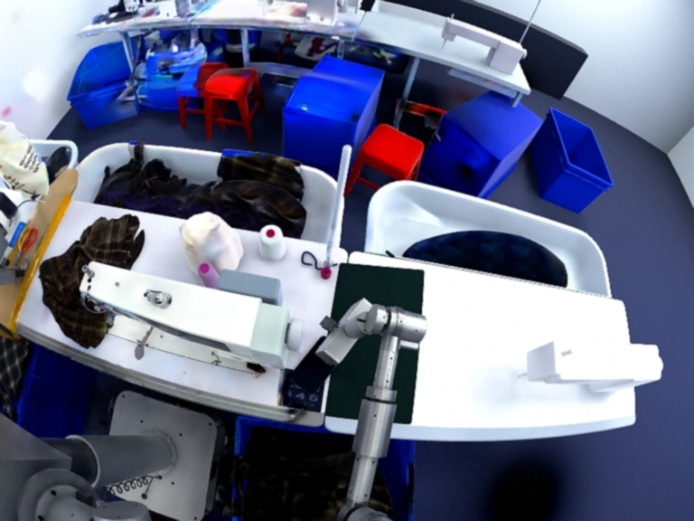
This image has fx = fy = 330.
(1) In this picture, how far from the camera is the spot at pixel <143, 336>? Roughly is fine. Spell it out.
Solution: eighty-four centimetres
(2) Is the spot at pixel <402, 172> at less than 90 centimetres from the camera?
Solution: no
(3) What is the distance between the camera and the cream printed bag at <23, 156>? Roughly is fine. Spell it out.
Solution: seventy-four centimetres
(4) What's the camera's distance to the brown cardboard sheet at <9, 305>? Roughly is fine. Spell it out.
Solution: seventy-seven centimetres
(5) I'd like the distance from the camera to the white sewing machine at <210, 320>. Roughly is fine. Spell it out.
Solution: sixty-seven centimetres
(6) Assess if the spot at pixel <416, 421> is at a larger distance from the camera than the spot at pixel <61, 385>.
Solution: no
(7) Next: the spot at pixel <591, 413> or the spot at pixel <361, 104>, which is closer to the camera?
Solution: the spot at pixel <591, 413>
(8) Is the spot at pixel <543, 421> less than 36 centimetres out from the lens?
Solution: no
